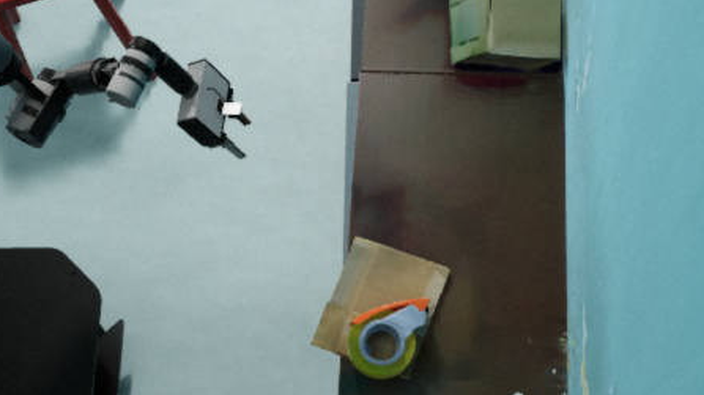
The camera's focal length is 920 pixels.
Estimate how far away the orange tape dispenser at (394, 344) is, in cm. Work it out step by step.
True size ≈ 11.8 cm
Opposite edges: (382, 307), (403, 369)
Apparent size = √((403 - 382)² + (369 - 307)²) = 65 px
Depth = focal length · true size / apparent size = 920 · 11.8 / 65 = 167.0 cm
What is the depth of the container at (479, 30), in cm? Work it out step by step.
True size ≈ 22.1 cm
Opposite edges: (450, 18), (560, 18)
Apparent size = 560 - 450 = 110 px
Depth = focal length · true size / apparent size = 920 · 22.1 / 110 = 184.8 cm
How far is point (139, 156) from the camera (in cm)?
266.3
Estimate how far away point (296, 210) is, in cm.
260.7
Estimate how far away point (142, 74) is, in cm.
161.7
